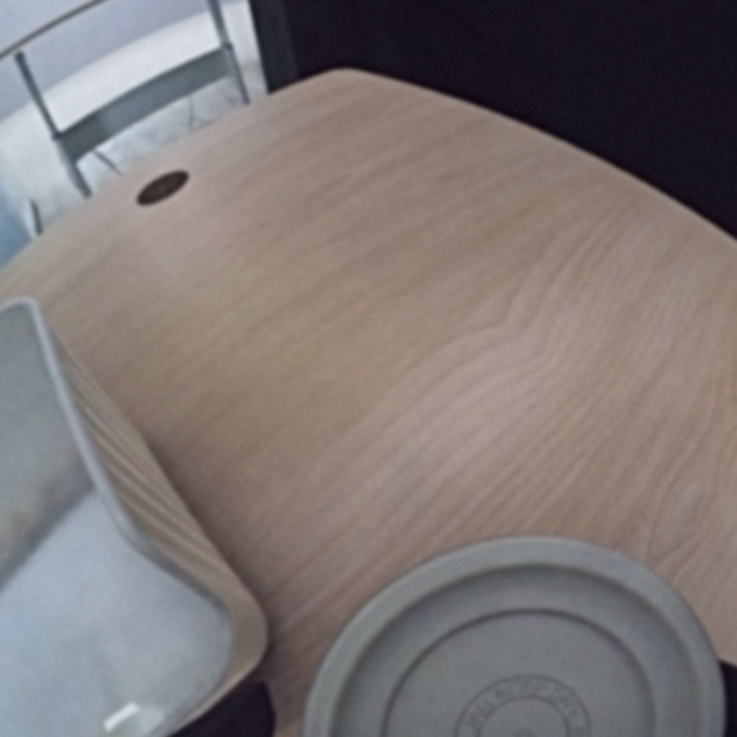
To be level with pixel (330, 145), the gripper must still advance 10.6 inches.
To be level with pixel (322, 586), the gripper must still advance 2.8 inches.
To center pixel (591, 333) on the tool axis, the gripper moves 2.5 inches to the right and 2.9 inches up.
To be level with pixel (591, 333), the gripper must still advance 5.7 inches.
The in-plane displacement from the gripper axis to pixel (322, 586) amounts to 2.1 inches to the left and 0.6 inches down.
